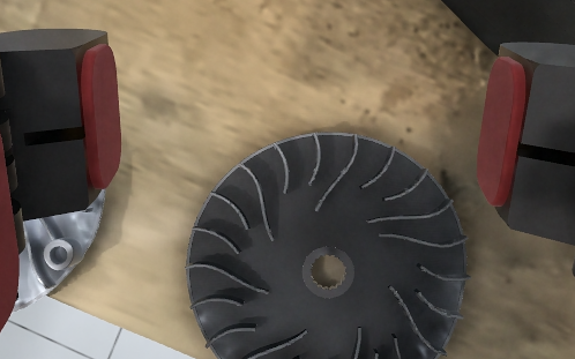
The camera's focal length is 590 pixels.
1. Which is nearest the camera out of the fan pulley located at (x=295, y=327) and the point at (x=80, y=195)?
The point at (x=80, y=195).
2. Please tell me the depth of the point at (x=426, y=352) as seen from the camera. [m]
Roughly 0.257 m.
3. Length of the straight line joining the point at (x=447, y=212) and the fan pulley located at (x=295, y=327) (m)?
Best guess: 0.084 m.
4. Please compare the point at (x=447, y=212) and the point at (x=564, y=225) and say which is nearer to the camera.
The point at (x=564, y=225) is the nearer one.
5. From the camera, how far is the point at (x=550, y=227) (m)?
0.131 m from the camera.
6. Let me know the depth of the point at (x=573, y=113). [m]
Roughly 0.123 m from the viewpoint.
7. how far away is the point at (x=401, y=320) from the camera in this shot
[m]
Estimated at 0.258 m.
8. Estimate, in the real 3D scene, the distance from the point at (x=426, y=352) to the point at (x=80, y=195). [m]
They're about 0.177 m apart.
